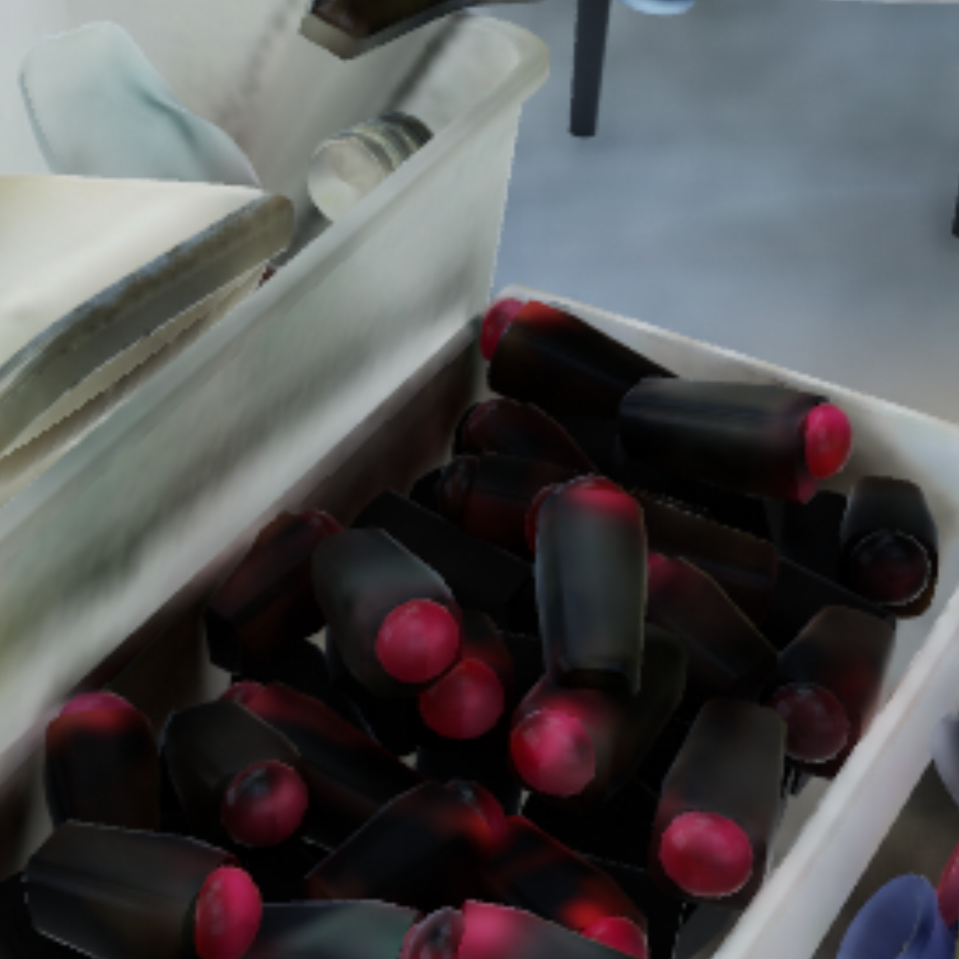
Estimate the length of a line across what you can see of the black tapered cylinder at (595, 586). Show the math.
Physical size ≈ 1.6 cm
Edge pixels: (536, 586), (647, 586)
Size in pixels = 647 - 536 = 111 px
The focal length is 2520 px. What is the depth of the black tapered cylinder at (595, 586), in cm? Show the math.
Distance = focal length × physical size / size in pixels = 2520 × 1.6 / 111 = 36.3 cm
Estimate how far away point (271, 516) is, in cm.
40.9
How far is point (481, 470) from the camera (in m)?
0.43
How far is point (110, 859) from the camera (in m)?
0.33
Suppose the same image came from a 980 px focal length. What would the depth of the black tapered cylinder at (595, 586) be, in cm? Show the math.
Distance = focal length × physical size / size in pixels = 980 × 1.6 / 111 = 14.1 cm
